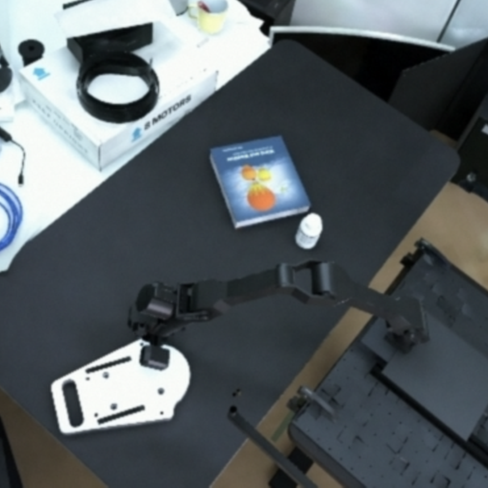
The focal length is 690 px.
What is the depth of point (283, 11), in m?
2.711
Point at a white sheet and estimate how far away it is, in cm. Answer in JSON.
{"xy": [128, 13], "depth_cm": 181.7}
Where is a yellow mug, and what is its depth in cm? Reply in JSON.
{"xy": [209, 0], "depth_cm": 217.6}
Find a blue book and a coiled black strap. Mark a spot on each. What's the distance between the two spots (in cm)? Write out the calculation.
Blue book: at (249, 190), depth ≈ 180.2 cm
Coiled black strap: at (91, 70), depth ≈ 177.0 cm
Offset across the image ≈ 50.7 cm
Depth offset = 180.2 - 177.0 = 3.2 cm
Distance = sqrt(offset across the image^2 + depth offset^2) = sqrt(50.7^2 + 3.2^2) = 50.8 cm
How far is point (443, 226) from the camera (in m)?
2.825
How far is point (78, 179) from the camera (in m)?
1.801
